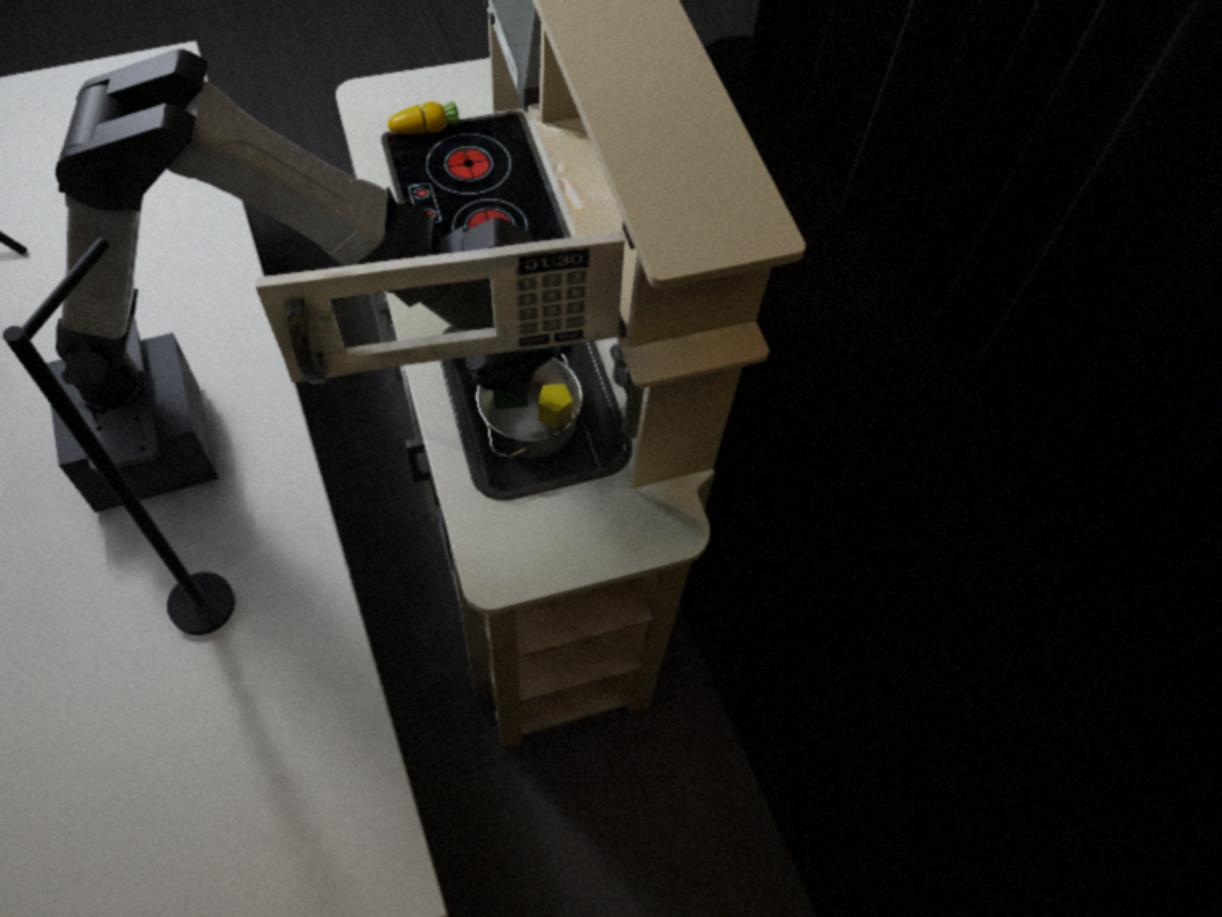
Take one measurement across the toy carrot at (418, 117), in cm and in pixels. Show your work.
Actual size: about 9.0 cm
Endpoints: (388, 121), (457, 114)
Size in pixels = sqrt((457 - 388)^2 + (121 - 114)^2) = 69 px
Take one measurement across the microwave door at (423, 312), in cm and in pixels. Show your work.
Actual size: about 27.7 cm
Endpoints: (272, 332), (621, 287)
Size in pixels = sqrt((621 - 272)^2 + (332 - 287)^2) = 352 px
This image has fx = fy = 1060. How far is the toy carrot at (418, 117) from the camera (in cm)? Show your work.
Depth = focal length * actual size / size in pixels = 1060 * 9.0 / 69 = 138.3 cm
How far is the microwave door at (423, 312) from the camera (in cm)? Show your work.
Depth = focal length * actual size / size in pixels = 1060 * 27.7 / 352 = 83.4 cm
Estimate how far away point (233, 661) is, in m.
1.138
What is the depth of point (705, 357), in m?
0.912
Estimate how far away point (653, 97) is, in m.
0.871
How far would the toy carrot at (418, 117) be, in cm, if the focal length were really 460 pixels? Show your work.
Depth = focal length * actual size / size in pixels = 460 * 9.0 / 69 = 60.0 cm
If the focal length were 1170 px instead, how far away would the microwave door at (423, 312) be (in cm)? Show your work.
Depth = focal length * actual size / size in pixels = 1170 * 27.7 / 352 = 92.1 cm
